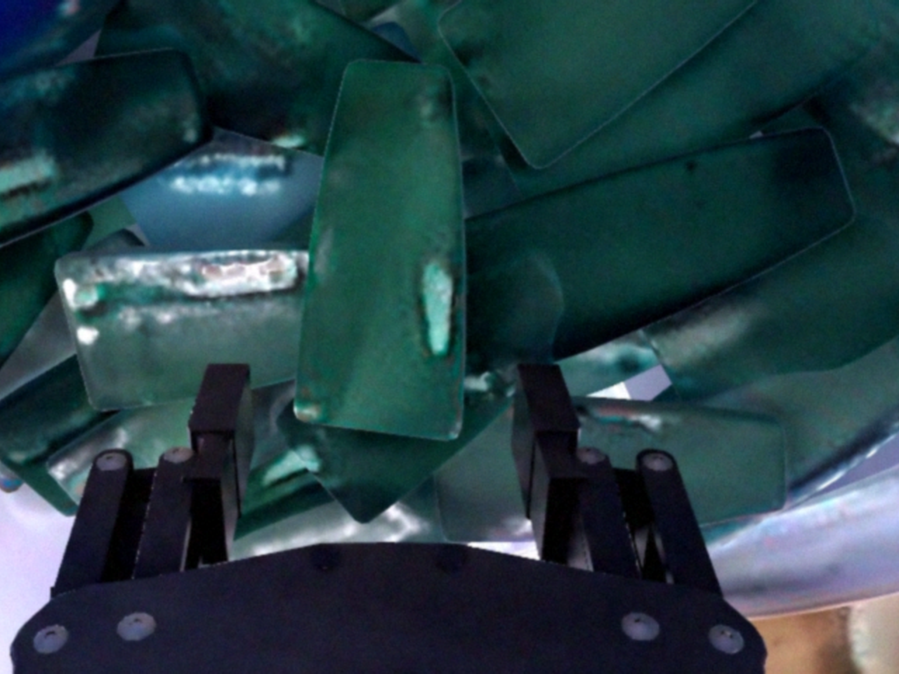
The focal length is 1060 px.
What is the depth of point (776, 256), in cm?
21.9
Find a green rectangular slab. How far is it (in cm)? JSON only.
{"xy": [391, 134], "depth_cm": 21.3}
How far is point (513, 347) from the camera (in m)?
0.236
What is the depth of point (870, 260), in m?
0.224
